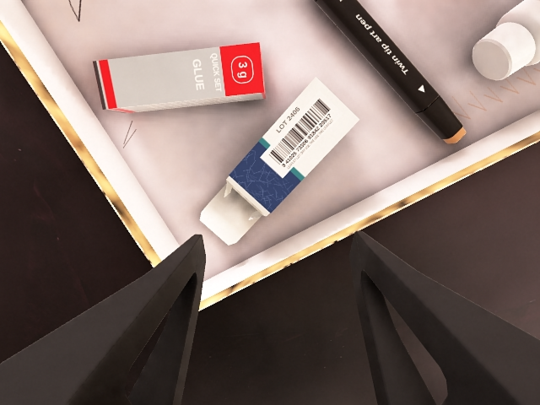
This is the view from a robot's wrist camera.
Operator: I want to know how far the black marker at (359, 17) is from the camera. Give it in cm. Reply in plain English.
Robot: That's 16.5 cm.
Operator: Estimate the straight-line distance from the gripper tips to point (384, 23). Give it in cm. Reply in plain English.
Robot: 15.8 cm away.
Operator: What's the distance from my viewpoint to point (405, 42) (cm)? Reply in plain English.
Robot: Looks like 18.1 cm.
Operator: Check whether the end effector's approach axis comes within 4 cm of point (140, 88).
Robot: No
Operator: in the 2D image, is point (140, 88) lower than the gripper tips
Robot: No.
